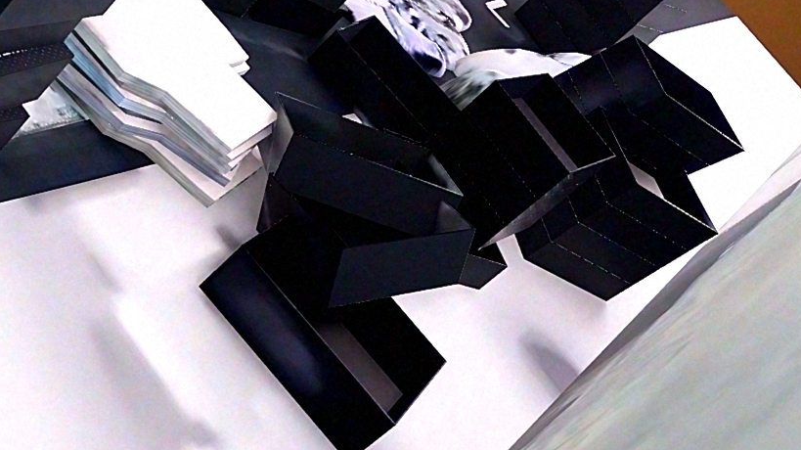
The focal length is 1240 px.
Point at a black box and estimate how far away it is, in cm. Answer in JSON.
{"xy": [313, 145], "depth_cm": 112.8}
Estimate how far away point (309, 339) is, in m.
1.02
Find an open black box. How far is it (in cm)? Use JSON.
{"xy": [362, 362], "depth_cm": 114.2}
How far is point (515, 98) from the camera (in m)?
1.46
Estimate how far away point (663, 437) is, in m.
0.64
